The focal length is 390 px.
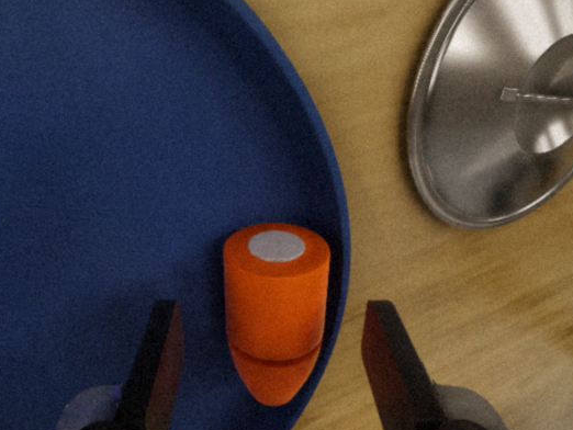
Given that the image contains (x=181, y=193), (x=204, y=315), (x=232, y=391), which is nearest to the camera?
(x=181, y=193)

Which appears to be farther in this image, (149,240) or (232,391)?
(232,391)

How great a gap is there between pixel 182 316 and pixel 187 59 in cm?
8.6

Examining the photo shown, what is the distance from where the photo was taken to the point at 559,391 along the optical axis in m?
0.319

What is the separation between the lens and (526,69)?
0.461 feet

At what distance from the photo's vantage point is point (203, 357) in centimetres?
15.1

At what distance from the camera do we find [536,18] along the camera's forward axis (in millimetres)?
136

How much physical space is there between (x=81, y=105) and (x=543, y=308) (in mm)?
272

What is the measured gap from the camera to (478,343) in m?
0.239

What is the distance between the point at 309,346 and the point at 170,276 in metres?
0.049

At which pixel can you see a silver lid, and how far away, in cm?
(487,156), 15.5 cm

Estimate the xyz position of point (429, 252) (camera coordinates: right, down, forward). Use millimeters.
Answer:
(64, 17, 185)

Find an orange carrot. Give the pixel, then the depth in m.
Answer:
[265, 286], 0.109 m

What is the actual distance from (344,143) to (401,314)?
9.8 centimetres

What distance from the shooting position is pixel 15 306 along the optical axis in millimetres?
111

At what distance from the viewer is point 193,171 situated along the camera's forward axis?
0.117 meters

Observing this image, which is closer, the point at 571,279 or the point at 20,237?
the point at 20,237

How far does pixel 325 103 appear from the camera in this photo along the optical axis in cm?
12.9

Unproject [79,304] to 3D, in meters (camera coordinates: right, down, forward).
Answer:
(-0.065, 0.028, 0.120)
